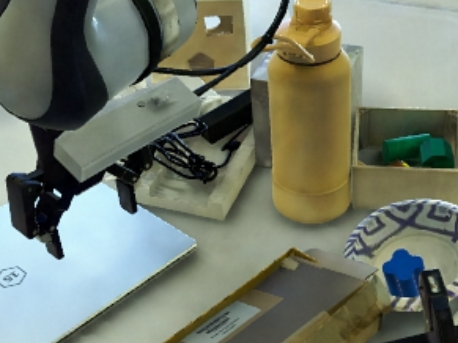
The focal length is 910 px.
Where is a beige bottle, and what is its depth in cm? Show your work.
Position in the image: (313, 112)
Opposite edges: (271, 136), (350, 136)
Size in the image = 350 - 271 = 79 px
Actual size ≈ 8.9 cm
Distance = focal length * actual size / size in the image = 910 * 8.9 / 79 = 102.5 cm
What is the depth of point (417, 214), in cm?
100.2
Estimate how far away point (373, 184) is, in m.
1.06
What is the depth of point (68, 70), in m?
0.61
